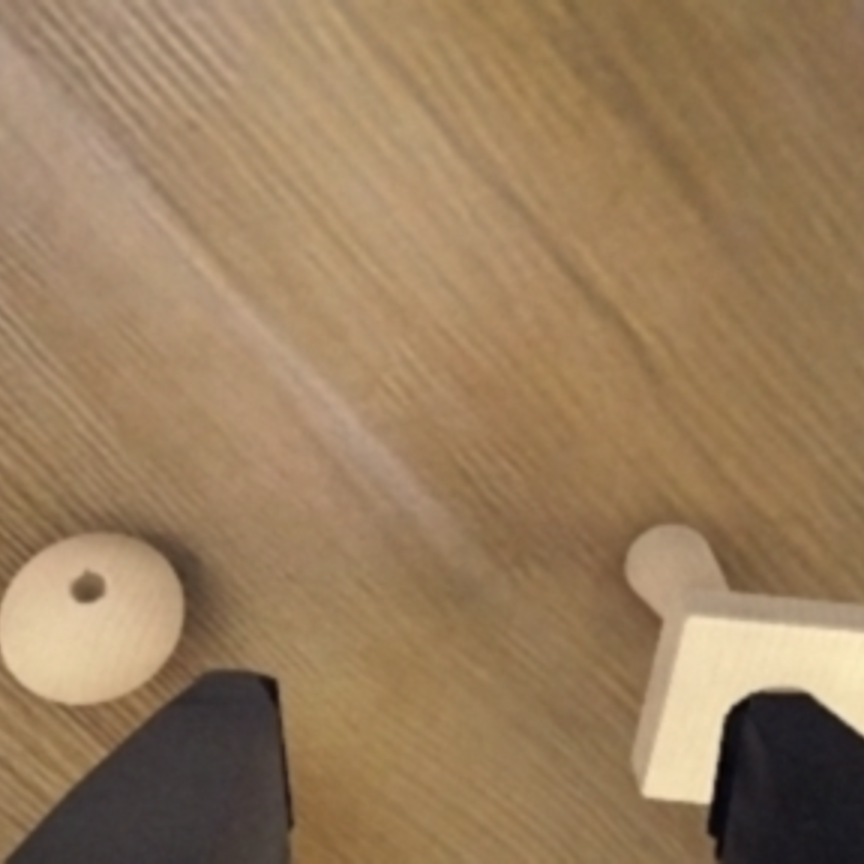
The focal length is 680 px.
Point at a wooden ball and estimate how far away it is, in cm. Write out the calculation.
Position in the image: (79, 586)
Endpoints: (90, 534), (90, 705)
Size in pixels = 705 - 534 = 171 px
Physical size ~ 3.9 cm
Distance = focal length * physical size / size in pixels = 680 * 3.9 / 171 = 15.5 cm
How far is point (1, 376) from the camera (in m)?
0.173
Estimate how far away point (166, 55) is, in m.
0.154
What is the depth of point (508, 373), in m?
0.175
